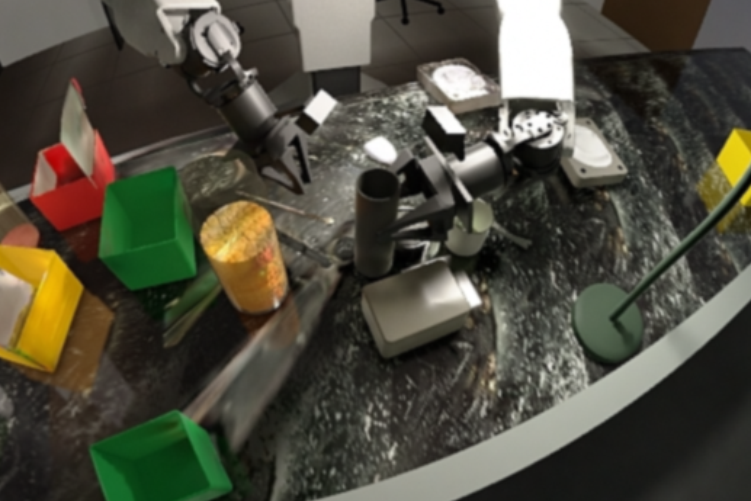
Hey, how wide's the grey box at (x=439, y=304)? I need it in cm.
11.1 cm.
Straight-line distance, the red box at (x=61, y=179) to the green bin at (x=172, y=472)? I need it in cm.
53.6 cm.
